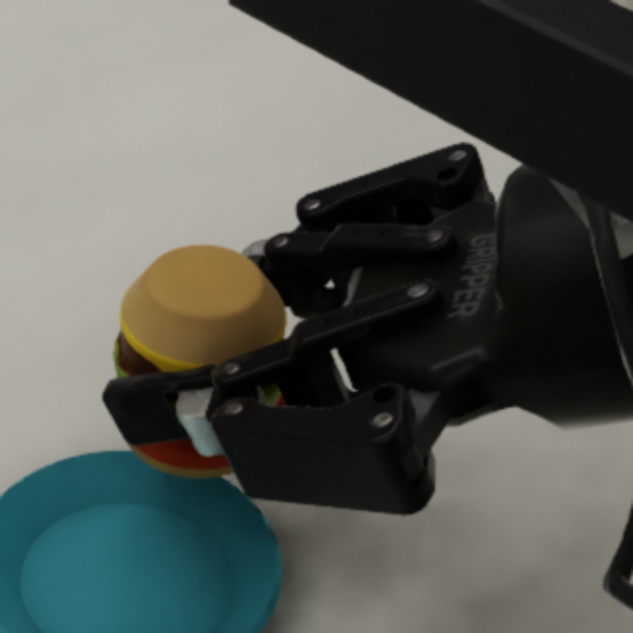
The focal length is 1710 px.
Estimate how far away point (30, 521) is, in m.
0.543
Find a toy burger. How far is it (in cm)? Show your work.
Pixel: (202, 305)
Endpoints: (120, 322), (276, 289)
Size in the image = √((276 − 120)² + (322 − 289)²) = 159 px
True size ≈ 4.7 cm
Depth = focal length × true size ÷ size in the image = 1710 × 4.7 ÷ 159 = 50.5 cm
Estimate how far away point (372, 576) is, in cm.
54.2
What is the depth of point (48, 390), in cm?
60.1
